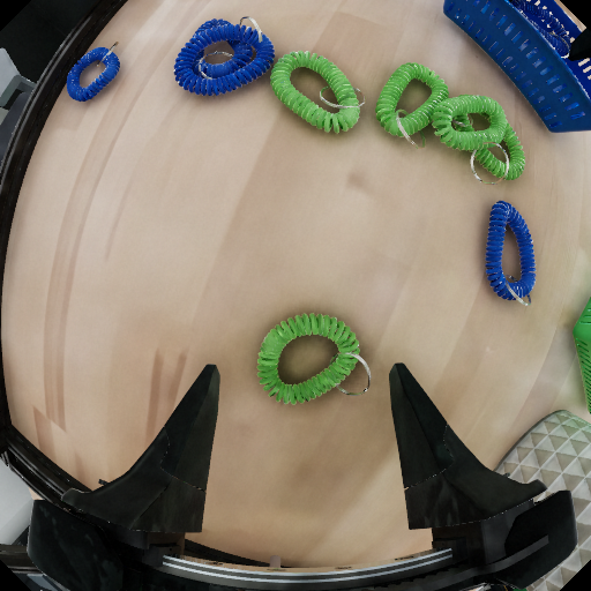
the green ring at pixel (304, 389) camera depth: 131 millimeters
range to the spot at pixel (271, 19): 113 millimeters
distance camera to the spot at pixel (588, 375): 126 millimeters
spatial distance the blue ring at pixel (526, 262) to the spot at pixel (389, 249): 93 millimeters
